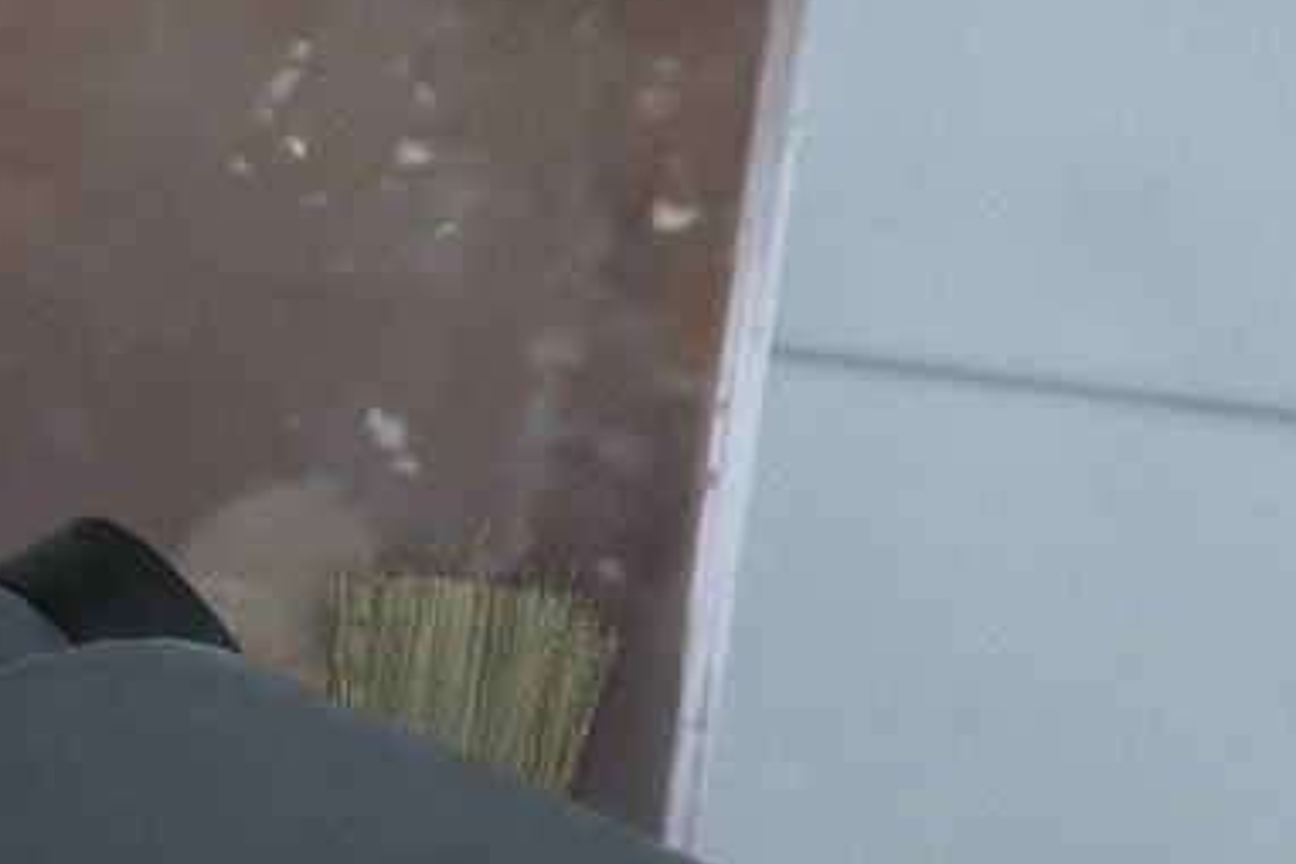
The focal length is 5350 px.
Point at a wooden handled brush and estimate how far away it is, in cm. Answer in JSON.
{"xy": [508, 644], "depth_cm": 97.9}
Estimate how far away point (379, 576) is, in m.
0.980
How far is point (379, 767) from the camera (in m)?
0.475
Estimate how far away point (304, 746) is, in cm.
48.5
